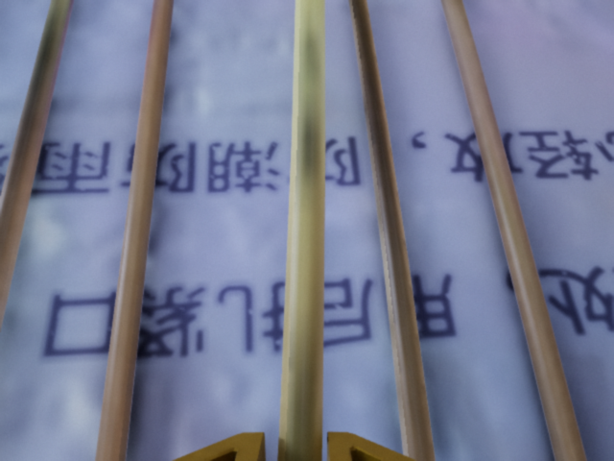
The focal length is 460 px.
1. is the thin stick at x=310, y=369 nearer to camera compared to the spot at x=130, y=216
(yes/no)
Yes
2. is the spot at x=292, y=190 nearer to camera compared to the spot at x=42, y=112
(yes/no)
Yes
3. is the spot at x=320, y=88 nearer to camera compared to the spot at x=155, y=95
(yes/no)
Yes
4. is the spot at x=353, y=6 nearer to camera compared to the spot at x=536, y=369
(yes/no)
No
